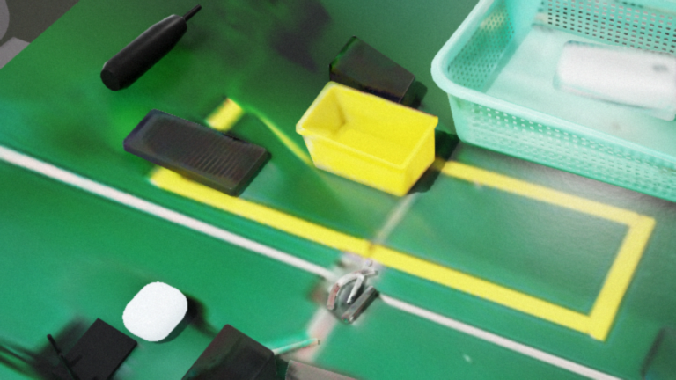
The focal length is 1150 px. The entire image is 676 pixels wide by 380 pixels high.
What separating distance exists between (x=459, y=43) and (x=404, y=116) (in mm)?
113

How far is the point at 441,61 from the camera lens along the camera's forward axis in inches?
52.96

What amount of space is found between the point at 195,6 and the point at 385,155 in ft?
1.269

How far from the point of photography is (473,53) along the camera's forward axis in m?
1.415

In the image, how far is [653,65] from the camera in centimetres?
145.7

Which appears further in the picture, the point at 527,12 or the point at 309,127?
the point at 527,12

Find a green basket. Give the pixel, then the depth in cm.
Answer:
[617,149], 123.3 cm

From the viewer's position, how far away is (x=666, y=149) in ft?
4.479

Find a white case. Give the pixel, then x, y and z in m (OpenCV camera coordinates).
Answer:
(138, 315), at (-0.202, 0.127, 1.162)

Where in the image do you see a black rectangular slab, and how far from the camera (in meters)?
[157, 139], 1.387 meters

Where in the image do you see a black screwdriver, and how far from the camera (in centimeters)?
[170,32], 151.7 centimeters

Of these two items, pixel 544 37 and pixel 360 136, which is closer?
pixel 360 136

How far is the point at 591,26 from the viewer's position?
1.509 m

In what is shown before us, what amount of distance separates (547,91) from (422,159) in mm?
223

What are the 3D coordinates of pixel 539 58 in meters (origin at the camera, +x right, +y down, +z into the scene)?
(0.263, -0.172, 1.501)

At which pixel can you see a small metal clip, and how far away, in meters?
[333, 295], 1.203 meters

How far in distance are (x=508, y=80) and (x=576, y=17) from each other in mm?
135

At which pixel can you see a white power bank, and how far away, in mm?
(638,82), 1432 mm

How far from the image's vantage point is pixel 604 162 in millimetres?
1291

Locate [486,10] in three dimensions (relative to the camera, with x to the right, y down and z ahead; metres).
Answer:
(0.185, -0.223, 1.430)

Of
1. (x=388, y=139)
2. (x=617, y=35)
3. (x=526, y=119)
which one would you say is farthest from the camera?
(x=617, y=35)

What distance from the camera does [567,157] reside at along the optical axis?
1.320 metres

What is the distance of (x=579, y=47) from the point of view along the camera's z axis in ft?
4.884
